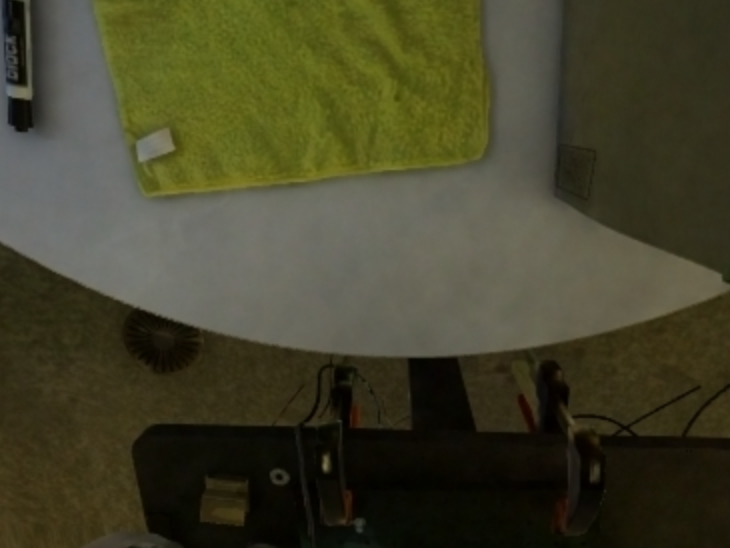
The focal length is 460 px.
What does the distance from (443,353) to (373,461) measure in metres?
0.124

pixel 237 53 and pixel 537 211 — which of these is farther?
pixel 537 211

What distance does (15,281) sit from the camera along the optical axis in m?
1.254

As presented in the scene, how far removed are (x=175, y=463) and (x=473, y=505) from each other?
29.3 centimetres

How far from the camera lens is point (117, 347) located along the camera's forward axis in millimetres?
1299

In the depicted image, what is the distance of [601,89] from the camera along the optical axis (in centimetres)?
30.8

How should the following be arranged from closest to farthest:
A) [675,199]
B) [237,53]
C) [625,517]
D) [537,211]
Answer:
[675,199] → [237,53] → [537,211] → [625,517]

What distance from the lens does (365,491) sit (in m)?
0.444

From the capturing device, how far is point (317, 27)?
14.68 inches

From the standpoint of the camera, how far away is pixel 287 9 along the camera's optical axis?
1.212ft

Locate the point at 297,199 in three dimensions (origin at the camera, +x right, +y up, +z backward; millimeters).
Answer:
(-60, 68, -420)

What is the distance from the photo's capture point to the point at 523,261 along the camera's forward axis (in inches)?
16.78

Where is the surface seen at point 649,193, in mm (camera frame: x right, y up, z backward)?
(158, 45, -253)

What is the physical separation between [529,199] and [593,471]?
0.233 metres

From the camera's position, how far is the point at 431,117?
1.276 ft

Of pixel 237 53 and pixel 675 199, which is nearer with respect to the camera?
pixel 675 199

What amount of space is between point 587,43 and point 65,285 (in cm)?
133.7

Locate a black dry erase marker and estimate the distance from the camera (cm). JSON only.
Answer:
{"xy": [11, 5], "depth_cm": 36.8}
